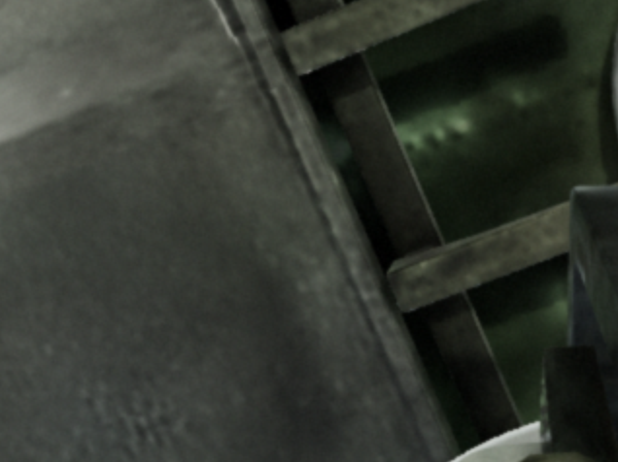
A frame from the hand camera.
### Could you tell me how far apart the spot at pixel (405, 387) and the spot at pixel (90, 406) really are (cm)? Answer in a sentence.
My estimate is 7.9 centimetres.

### Could you tell me how far apart the spot at pixel (543, 311) and the spot at pixel (399, 173) really are (cm)? Answer in a sentence.
My estimate is 6.7 centimetres.

### Could you tell me how far apart the spot at pixel (28, 439) and the spot at pixel (240, 142) really are (cm)? Answer in a sentence.
My estimate is 9.5 centimetres.

